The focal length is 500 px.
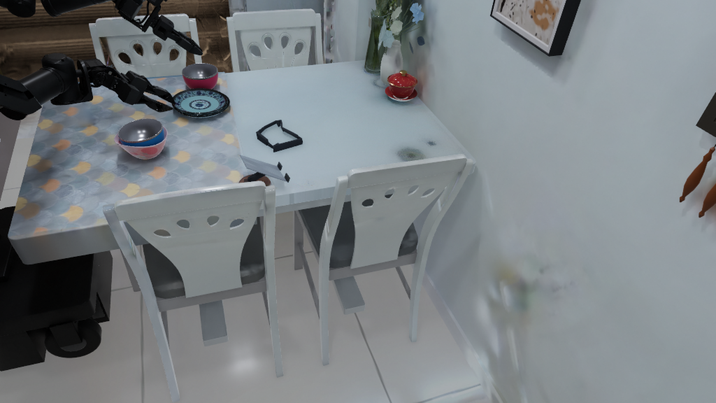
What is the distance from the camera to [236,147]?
154.8 cm

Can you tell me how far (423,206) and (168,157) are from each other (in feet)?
2.516

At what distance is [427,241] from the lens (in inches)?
65.07

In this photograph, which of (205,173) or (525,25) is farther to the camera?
(205,173)

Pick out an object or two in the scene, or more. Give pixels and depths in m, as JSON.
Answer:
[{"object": "phone stand", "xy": [261, 173], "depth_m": 1.358}, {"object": "blue floral plate", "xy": [199, 96], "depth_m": 1.740}, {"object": "white chair", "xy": [362, 235], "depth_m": 1.544}]

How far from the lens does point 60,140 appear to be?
4.989 ft

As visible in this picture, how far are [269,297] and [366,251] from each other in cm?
34.0

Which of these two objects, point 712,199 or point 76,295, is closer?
point 712,199

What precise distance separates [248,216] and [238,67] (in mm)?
992

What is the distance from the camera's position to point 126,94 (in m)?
1.392

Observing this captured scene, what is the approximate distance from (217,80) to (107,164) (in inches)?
20.90

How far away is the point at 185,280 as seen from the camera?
4.822 ft

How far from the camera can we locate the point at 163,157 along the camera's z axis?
1.484 m

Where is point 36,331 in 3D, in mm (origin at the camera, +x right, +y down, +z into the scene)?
(-1093, 441, 1709)

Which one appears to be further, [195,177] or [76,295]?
[76,295]

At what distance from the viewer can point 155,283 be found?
1.508m

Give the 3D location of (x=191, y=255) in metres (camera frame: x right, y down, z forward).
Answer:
(-0.453, 0.148, 1.372)

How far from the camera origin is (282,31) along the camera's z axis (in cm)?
204.5
